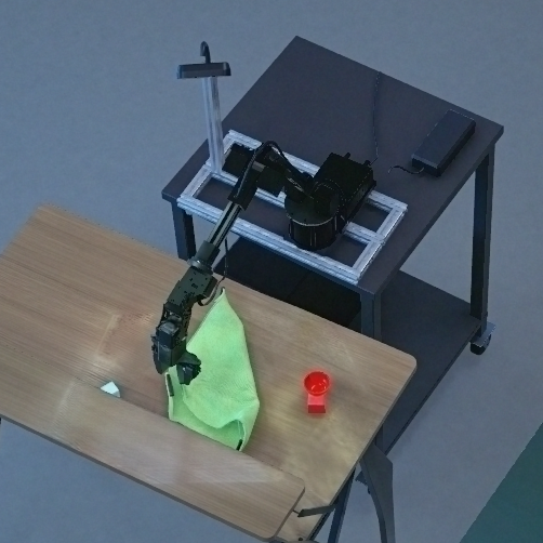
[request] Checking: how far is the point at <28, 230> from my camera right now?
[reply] Maybe 4.14 metres.
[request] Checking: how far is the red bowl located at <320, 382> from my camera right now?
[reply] Maybe 3.86 metres.
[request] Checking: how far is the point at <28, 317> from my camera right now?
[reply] Maybe 4.02 metres.
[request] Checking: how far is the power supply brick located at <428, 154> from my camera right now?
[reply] Maybe 4.15 metres.
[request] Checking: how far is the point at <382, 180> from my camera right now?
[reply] Maybe 4.16 metres.
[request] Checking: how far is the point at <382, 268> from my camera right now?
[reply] Maybe 4.03 metres.
